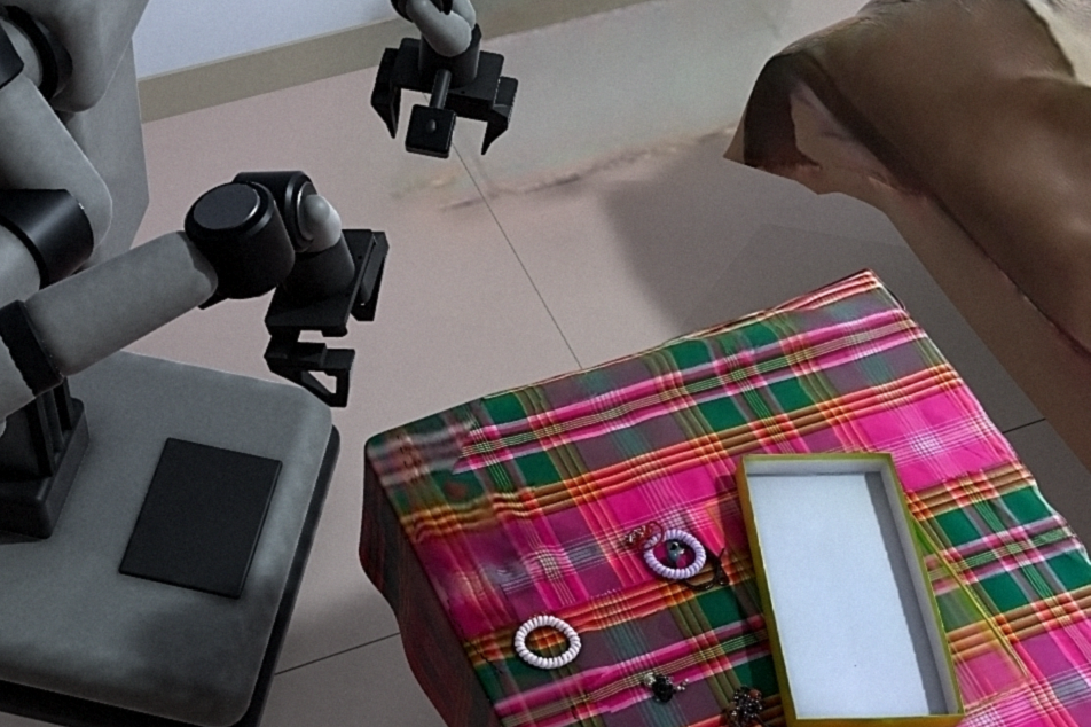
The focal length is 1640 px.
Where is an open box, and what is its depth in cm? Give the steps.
Location: (872, 596)
Endpoints: (763, 610), (929, 575)
Size in pixels = sqrt((929 - 763)^2 + (610 - 575)^2) = 170 px
Physical size ≈ 16.5 cm
Depth = focal length * physical size / size in pixels = 1640 * 16.5 / 170 = 159.2 cm
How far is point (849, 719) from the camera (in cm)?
146.3
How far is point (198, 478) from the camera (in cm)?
201.3
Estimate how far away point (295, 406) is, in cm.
208.9
